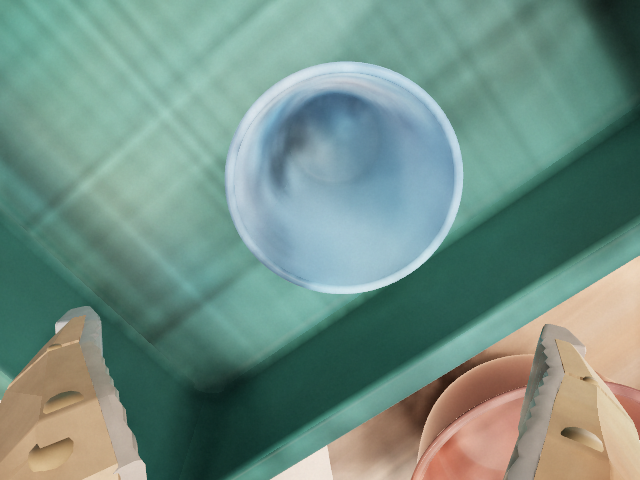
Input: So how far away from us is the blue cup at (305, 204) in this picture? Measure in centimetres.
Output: roughly 22.8 centimetres
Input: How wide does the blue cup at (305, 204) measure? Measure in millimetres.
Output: roughly 78 millimetres
